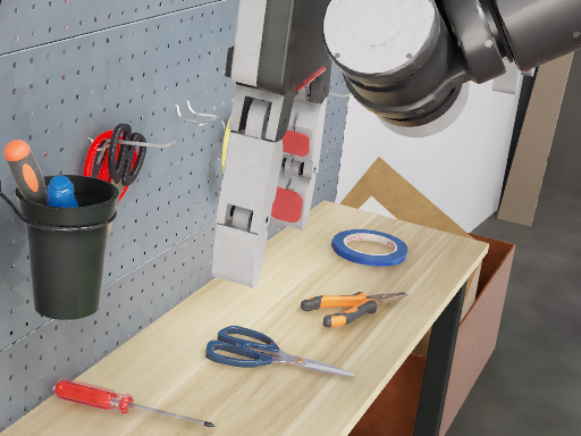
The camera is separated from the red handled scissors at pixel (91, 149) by 1105 millimetres.
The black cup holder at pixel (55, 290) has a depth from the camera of 976 millimetres.
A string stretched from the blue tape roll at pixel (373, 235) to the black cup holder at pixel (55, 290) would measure 779 millimetres.
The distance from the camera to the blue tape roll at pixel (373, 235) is 1673 millimetres.
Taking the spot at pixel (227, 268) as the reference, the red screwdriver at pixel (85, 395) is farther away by 316 millimetres.
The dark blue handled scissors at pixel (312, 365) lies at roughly 1279 millimetres from the camera.
